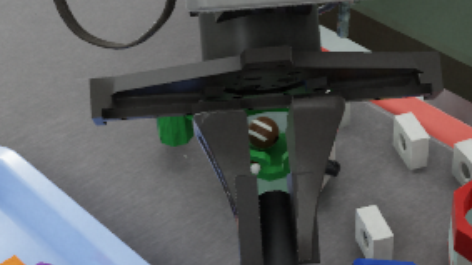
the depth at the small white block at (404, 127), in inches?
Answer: 26.4
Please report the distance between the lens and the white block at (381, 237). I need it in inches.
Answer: 23.3
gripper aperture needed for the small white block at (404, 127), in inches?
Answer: 1.5
